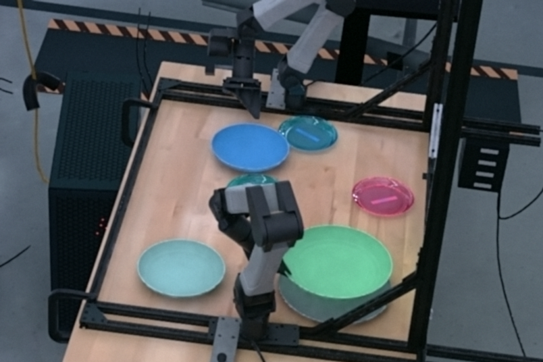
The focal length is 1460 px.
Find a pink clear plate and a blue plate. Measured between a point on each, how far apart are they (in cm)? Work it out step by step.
Pink clear plate: pixel (385, 190), depth ≈ 369.7 cm
Blue plate: pixel (263, 150), depth ≈ 377.2 cm
Gap across the image ≈ 32.8 cm
Depth gap = 377.2 − 369.7 = 7.5 cm
Total distance = √(gap across the image² + depth gap²) = √(32.8² + 7.5²) = 33.6 cm
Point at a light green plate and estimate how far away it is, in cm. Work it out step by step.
Location: (171, 261)
Edge pixels: (137, 268), (224, 268)
Size in the image = 224 − 137 = 87 px
True size ≈ 19.9 cm
Distance = focal length × true size ÷ size in the image = 1460 × 19.9 ÷ 87 = 334.0 cm
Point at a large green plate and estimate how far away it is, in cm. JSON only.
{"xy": [348, 258], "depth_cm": 339.3}
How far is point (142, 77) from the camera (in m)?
5.45
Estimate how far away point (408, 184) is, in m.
3.73
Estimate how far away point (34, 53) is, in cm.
550.3
